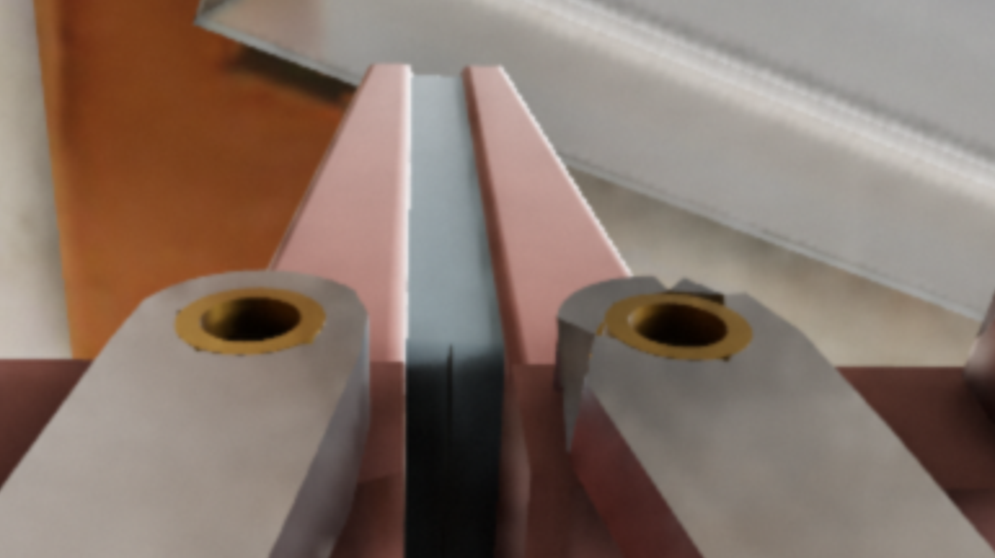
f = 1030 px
- sideways and up-down TCP shift to pixel 784,42: right: 1.8 inches and up: 0.2 inches
- pixel 76,138 distance (gripper tips): 3.0 inches
- fingertips to pixel 784,42 along approach axis: 1.3 inches
